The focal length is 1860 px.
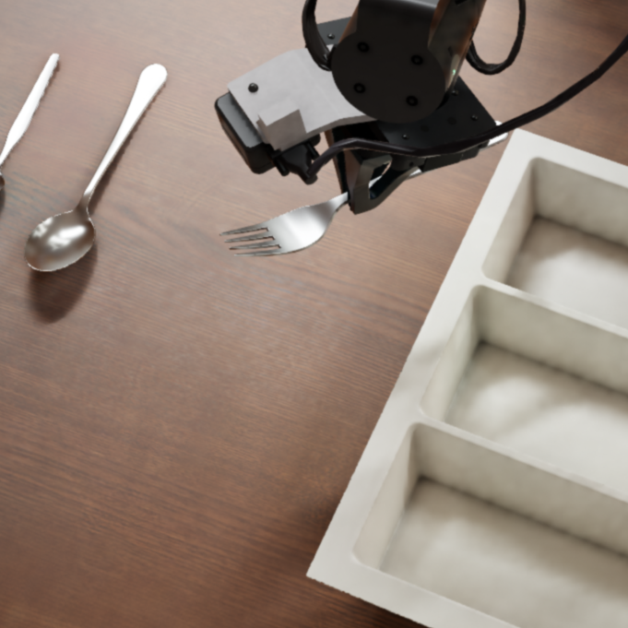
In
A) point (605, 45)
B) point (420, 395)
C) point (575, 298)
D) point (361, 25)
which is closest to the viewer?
point (361, 25)

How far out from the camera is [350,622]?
1083mm

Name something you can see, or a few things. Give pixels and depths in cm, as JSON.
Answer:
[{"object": "silver fork", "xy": [302, 234], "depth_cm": 106.0}, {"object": "large silver spoon", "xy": [47, 253], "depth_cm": 119.4}]

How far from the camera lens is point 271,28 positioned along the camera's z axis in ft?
4.246

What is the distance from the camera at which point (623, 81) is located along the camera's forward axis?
4.159ft

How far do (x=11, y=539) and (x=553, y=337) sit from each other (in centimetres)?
35.0

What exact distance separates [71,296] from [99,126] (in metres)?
0.132

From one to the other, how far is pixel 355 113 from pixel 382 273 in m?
0.247

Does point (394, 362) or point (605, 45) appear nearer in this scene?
point (394, 362)

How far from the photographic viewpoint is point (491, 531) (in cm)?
110.6

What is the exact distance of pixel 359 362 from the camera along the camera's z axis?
45.88 inches

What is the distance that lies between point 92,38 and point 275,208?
0.191 m

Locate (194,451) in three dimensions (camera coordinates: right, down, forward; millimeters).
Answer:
(-73, 84, 1137)

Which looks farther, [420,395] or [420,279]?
[420,279]

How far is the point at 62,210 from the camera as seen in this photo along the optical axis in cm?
122.3

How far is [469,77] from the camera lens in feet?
4.171

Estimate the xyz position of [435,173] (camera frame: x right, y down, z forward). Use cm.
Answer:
(8.1, -9.3, 123.3)

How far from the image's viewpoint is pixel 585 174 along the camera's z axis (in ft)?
3.839
